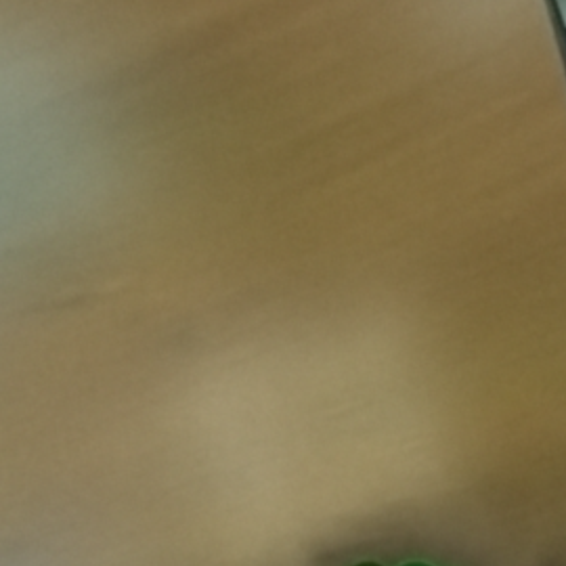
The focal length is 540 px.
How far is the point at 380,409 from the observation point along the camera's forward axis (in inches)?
4.32

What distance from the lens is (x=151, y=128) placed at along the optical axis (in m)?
0.095

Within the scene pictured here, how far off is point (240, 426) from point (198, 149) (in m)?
0.055

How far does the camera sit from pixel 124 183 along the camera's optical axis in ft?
0.330

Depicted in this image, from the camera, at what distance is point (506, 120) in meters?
0.082

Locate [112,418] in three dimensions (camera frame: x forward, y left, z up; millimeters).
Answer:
(122, 31, -23)

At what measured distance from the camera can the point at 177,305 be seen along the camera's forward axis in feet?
0.357

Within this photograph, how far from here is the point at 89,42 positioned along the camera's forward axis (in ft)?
0.299

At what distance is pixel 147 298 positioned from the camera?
109 mm

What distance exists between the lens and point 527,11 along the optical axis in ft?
0.242

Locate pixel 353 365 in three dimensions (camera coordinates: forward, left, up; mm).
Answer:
(107, -15, -14)

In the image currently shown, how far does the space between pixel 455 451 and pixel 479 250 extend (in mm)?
41

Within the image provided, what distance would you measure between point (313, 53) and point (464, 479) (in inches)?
3.39

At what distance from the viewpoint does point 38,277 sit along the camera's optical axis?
112 mm

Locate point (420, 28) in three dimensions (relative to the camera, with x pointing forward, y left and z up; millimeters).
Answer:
(79, -22, 42)
